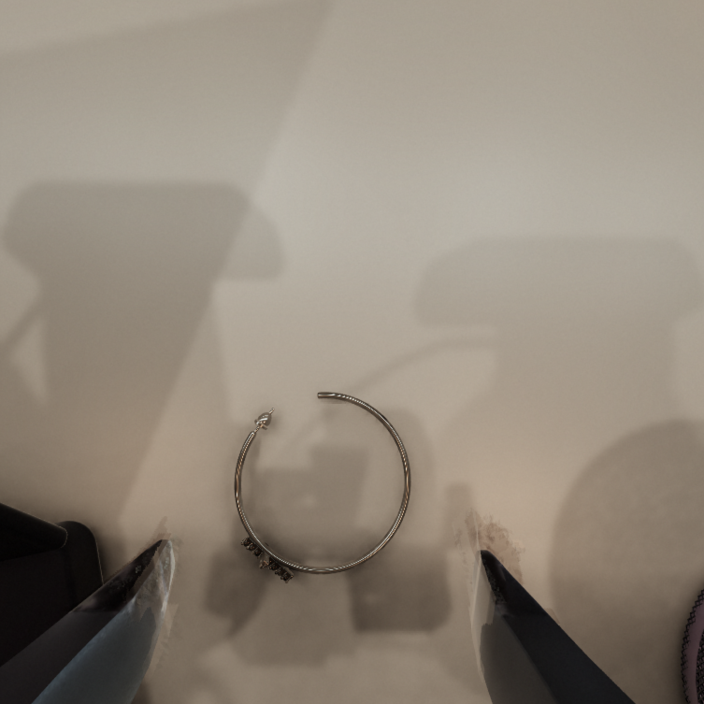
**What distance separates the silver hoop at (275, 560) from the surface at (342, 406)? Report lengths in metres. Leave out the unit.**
0.049

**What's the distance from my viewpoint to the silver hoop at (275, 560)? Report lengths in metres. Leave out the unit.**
0.126

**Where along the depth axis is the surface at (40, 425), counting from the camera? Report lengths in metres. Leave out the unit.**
0.137

